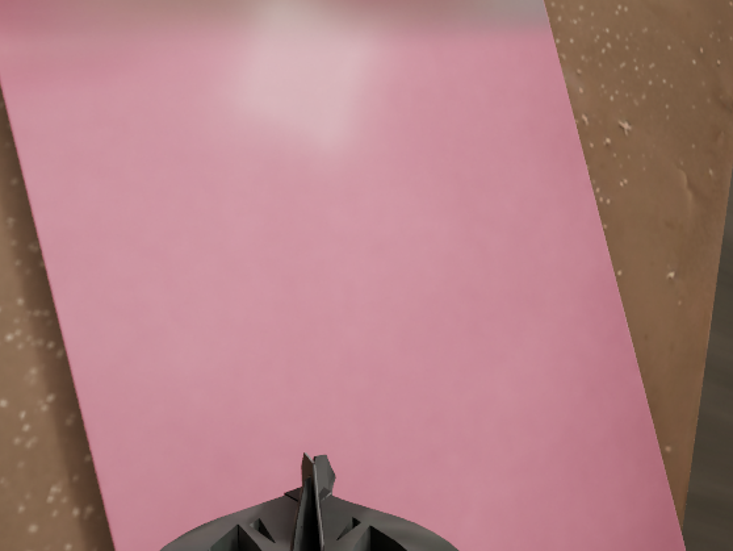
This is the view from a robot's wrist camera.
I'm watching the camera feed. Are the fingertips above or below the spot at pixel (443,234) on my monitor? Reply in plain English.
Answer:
In the photo, the fingertips are below the spot at pixel (443,234).
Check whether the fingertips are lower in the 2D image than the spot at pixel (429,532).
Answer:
No.
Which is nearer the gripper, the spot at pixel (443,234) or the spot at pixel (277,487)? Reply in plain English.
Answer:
Given the spot at pixel (277,487) and the spot at pixel (443,234), the closer one to the gripper is the spot at pixel (277,487).
